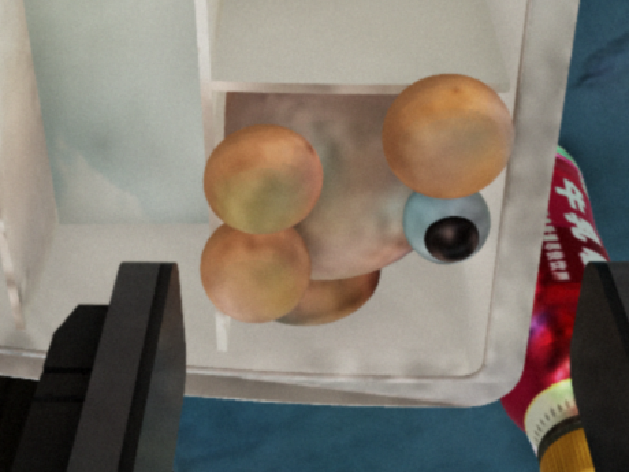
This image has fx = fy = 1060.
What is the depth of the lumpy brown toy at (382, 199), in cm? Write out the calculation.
Real size ≈ 4.0 cm
Edge pixels: (214, 213), (479, 191)
Size in pixels = √((479 - 214)² + (213 - 191)²) = 266 px
Depth = focal length × real size / size in pixels = 1060 × 4.0 / 266 = 15.9 cm
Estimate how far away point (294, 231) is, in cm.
17.4
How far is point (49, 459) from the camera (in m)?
0.11
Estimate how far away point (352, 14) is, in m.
0.18
